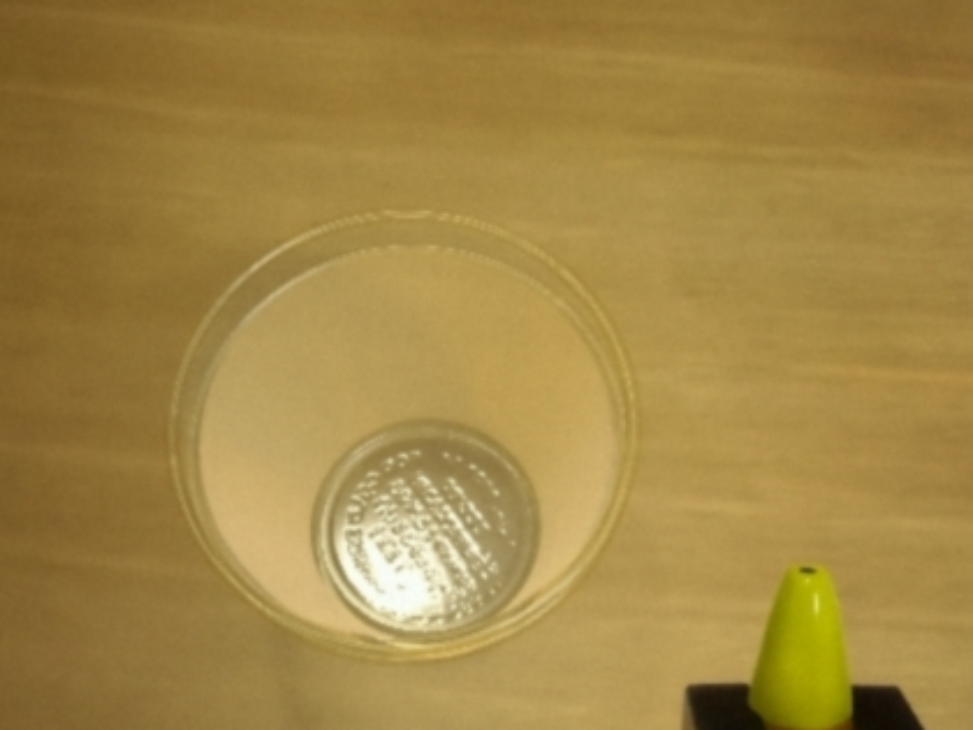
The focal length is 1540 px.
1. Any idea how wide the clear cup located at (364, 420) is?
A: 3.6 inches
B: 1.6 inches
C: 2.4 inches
A
